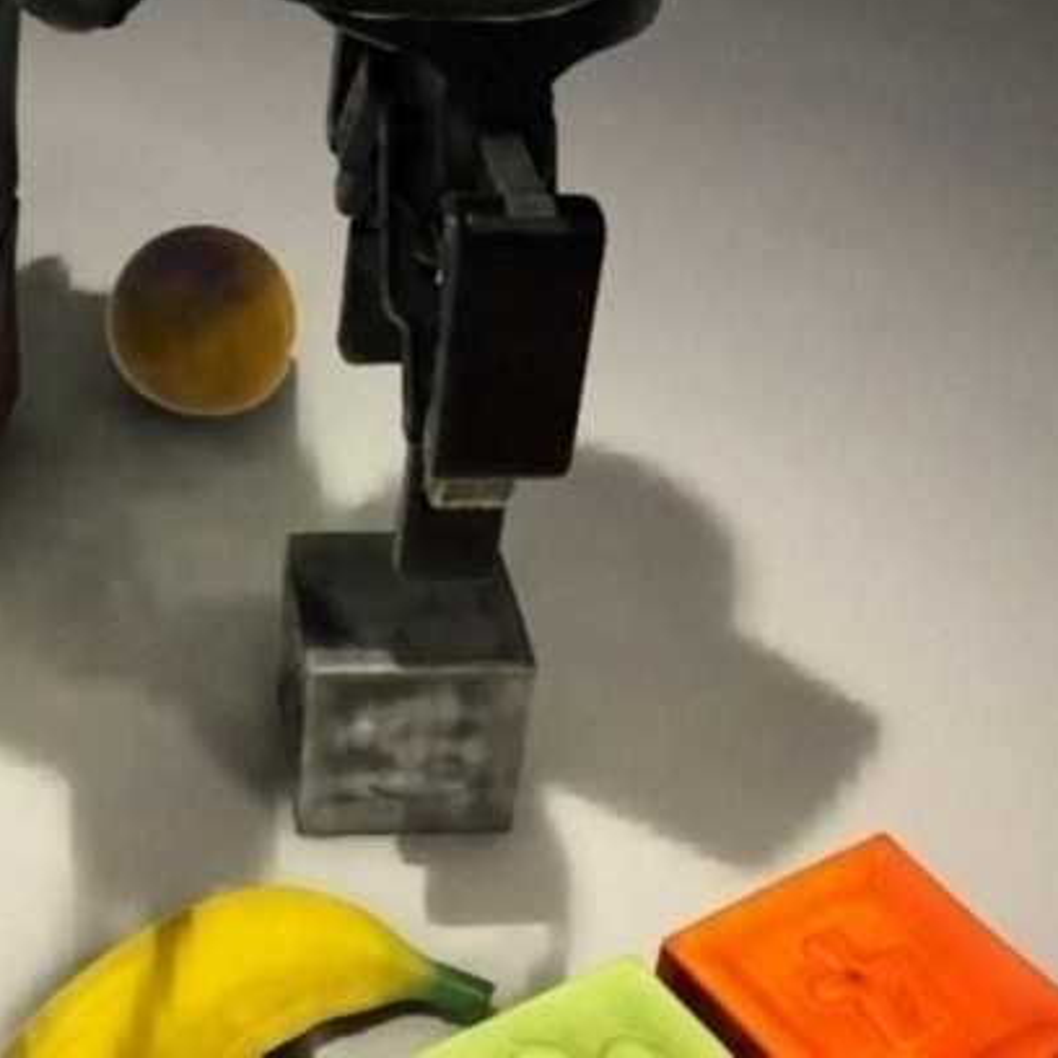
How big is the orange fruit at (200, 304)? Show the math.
True span ~ 5.7 cm
Opposite edges: (200, 226), (200, 414)
Span in pixels = 414 - 226 = 188 px
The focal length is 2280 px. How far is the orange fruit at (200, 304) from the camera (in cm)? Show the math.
Depth = focal length * true span / span in pixels = 2280 * 5.7 / 188 = 69.1 cm
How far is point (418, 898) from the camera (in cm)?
55.3
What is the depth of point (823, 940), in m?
0.41
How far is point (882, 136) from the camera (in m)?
0.90
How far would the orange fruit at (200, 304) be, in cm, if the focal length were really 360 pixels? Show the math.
Depth = focal length * true span / span in pixels = 360 * 5.7 / 188 = 10.9 cm
